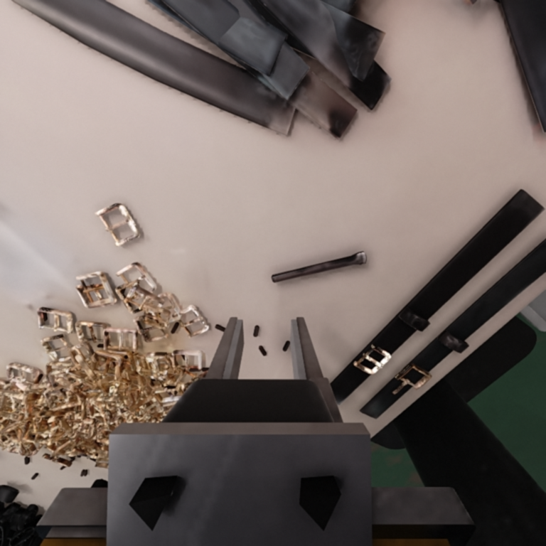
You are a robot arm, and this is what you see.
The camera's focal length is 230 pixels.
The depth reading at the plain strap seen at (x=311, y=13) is 105 mm.
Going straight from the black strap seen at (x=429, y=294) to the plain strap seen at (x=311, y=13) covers 174 mm.
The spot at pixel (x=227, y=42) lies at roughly 112 mm from the camera.
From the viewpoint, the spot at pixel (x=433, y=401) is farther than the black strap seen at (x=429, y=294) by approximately 303 mm.
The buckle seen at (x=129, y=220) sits 148 mm from the camera.
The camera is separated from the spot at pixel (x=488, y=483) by 343 mm.
